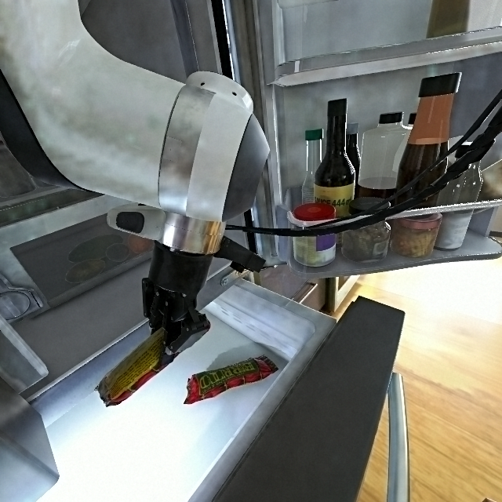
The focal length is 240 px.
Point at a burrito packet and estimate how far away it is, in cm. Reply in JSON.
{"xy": [234, 373], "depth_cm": 46.2}
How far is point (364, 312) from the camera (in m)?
0.419
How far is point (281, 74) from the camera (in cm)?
27.2
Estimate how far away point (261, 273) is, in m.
0.905
